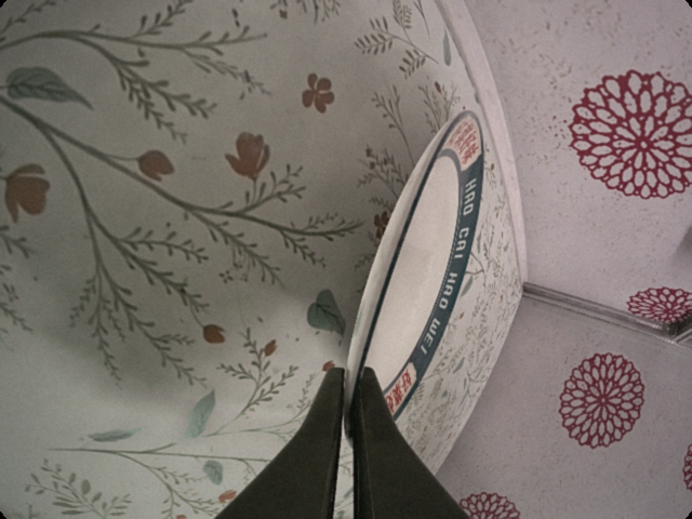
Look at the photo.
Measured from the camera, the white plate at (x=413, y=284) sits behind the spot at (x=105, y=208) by 83 mm.
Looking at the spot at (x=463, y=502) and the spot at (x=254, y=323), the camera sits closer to the spot at (x=254, y=323).
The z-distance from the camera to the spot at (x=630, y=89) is 137 mm.
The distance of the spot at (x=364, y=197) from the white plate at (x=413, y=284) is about 50 mm.
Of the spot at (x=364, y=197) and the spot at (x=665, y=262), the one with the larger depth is the spot at (x=665, y=262).
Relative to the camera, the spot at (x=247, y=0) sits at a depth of 72 mm.
